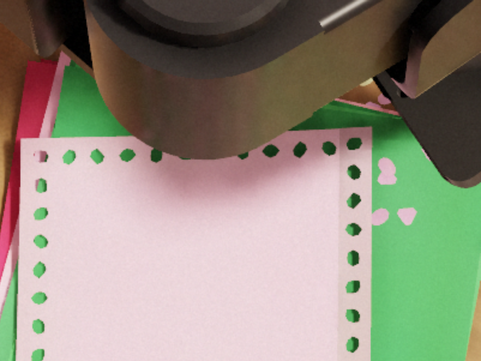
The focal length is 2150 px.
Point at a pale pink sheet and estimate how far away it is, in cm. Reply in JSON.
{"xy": [13, 253], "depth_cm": 74.0}
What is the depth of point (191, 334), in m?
0.72
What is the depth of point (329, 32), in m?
0.48
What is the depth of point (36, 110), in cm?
75.0
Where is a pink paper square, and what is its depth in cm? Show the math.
Pixel: (179, 260)
Endpoints: (17, 274), (338, 274)
Size in the image = 338 - 17 = 321 px
Real size ≈ 10.9 cm
Distance from the camera = focal length * real size / size in the image = 2150 * 10.9 / 321 = 73.0 cm
